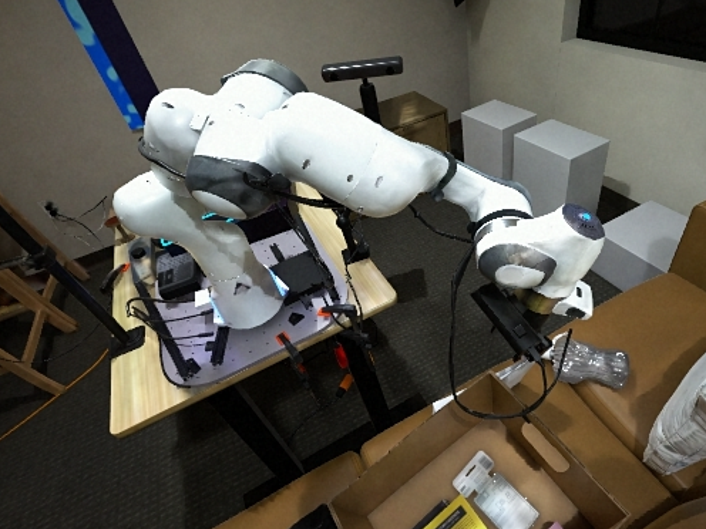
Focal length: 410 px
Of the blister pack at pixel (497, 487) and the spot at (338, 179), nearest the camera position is the spot at (338, 179).
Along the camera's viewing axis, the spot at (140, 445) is 1.80 m out.
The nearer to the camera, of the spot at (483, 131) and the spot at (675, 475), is the spot at (675, 475).
